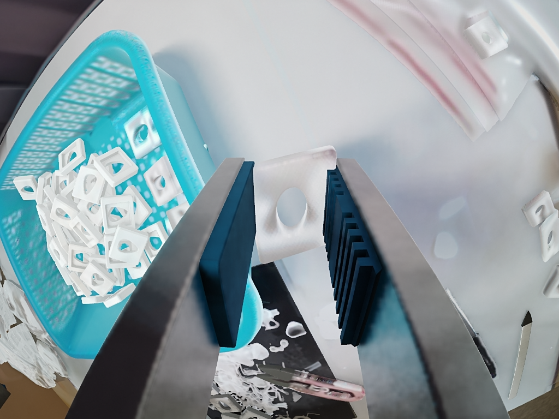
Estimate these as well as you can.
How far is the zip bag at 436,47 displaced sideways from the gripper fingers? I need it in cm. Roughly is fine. Right 10 cm
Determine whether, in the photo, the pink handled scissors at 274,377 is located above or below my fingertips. Below
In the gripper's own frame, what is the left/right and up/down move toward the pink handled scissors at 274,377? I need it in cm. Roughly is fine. Left 1 cm, down 21 cm
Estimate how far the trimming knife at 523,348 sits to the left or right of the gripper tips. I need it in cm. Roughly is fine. Right 24 cm
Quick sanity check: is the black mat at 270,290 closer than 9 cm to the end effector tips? No
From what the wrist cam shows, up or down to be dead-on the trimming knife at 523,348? Down
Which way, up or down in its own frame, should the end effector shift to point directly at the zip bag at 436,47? Up
